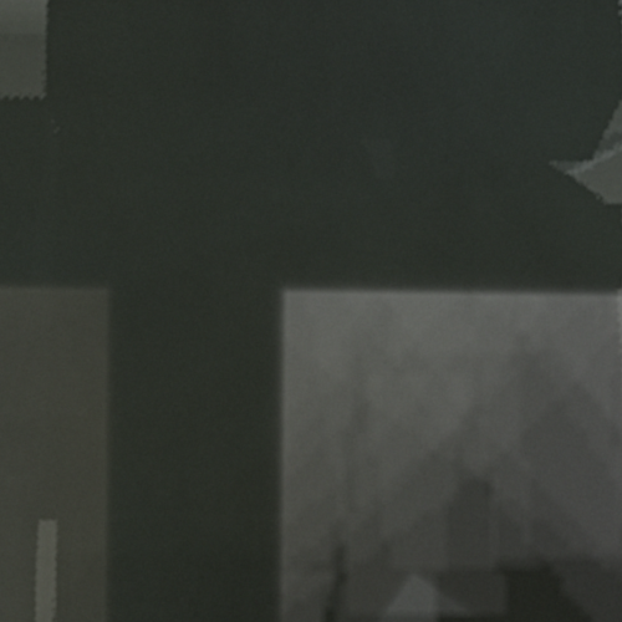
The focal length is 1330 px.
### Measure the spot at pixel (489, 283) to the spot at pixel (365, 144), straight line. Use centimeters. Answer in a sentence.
Going straight from the spot at pixel (489, 283) to the spot at pixel (365, 144) covers 1.0 centimeters.

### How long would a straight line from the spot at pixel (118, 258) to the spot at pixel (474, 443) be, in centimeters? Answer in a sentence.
distance from the spot at pixel (118, 258) to the spot at pixel (474, 443) is roughly 2.3 centimeters

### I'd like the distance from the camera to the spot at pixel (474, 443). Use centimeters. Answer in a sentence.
From the look of it, the spot at pixel (474, 443) is 7.6 centimeters from the camera.

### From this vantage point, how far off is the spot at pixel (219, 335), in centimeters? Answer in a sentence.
The spot at pixel (219, 335) appears at a camera distance of 7.5 centimeters.

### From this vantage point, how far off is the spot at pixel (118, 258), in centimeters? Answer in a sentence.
Measured from the camera, the spot at pixel (118, 258) is 7.5 centimeters away.

